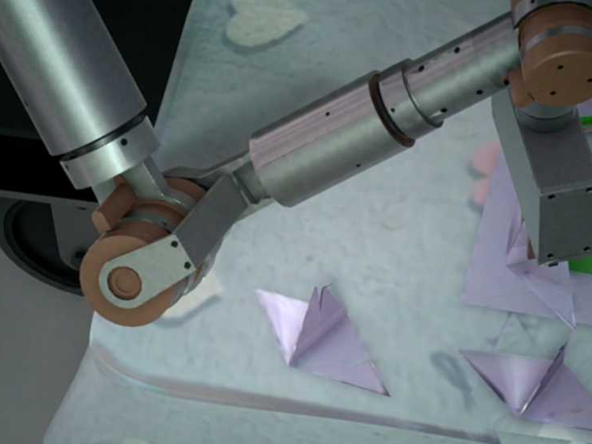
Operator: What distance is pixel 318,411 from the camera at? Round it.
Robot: About 2.5 m.
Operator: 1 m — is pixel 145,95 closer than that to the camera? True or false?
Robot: false
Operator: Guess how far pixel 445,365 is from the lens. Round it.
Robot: About 2.5 m from the camera.
